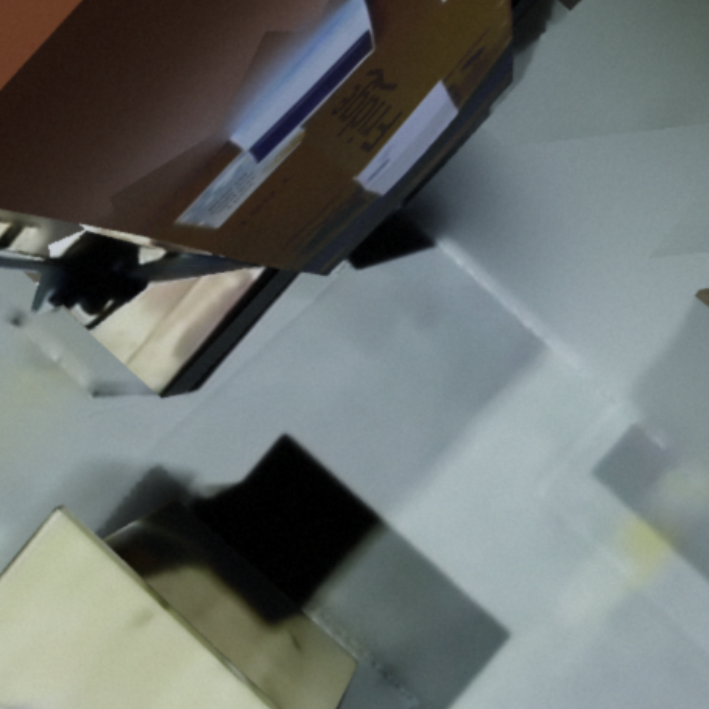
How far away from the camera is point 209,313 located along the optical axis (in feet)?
7.361

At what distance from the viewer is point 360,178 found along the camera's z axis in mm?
1692

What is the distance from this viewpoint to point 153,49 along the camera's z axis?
0.825 metres

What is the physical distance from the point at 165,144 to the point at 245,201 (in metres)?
0.351

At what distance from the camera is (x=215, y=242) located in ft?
4.565

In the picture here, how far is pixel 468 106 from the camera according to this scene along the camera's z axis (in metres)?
1.938

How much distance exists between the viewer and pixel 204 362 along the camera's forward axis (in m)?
2.324

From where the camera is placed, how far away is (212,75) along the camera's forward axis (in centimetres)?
95.3

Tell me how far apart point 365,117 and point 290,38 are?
44.5 cm

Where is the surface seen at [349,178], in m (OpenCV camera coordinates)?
(-0.007, -0.285, 1.648)

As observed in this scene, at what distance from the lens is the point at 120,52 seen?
2.589 feet

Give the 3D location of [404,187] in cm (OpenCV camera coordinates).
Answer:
(10.0, -34.0, 207.0)

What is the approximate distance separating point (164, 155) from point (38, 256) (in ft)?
4.514

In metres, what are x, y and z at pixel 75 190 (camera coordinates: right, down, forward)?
(-0.243, -0.146, 0.925)

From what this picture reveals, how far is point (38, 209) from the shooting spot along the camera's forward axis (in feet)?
2.943

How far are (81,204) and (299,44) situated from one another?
0.918 ft
